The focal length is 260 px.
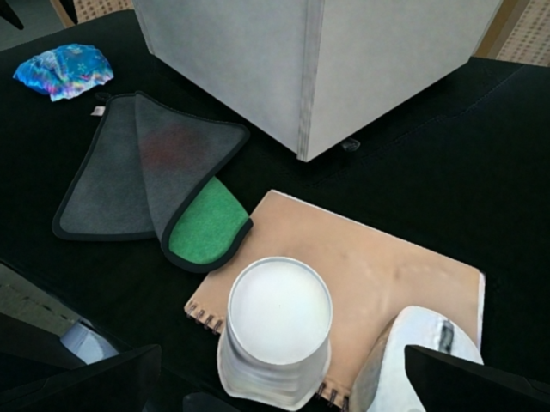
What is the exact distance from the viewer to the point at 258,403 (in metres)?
0.173

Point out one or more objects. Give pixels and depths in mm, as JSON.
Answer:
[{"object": "blue plastic packet", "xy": [75, 61], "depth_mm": 443}, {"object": "grey cloth", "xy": [170, 202], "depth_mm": 260}]

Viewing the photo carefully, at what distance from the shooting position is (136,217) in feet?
0.878

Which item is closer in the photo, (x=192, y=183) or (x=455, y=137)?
(x=192, y=183)

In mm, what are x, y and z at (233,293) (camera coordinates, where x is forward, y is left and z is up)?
(132, 21, -44)

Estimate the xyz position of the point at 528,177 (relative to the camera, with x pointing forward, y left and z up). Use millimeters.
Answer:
(306, -298, 34)

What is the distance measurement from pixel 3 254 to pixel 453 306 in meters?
0.401

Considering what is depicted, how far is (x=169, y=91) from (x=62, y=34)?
1.472 feet

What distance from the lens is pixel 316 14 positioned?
176 millimetres

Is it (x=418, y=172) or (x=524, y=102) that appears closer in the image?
(x=418, y=172)

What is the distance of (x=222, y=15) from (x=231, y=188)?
0.570 feet

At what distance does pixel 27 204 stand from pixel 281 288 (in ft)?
1.043

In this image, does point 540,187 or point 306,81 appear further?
point 540,187

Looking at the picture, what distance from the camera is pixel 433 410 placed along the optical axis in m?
0.076

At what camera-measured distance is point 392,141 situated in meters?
0.353

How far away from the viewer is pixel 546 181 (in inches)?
11.86

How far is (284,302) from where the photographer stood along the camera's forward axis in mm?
130

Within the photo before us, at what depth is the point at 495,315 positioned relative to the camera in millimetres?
207
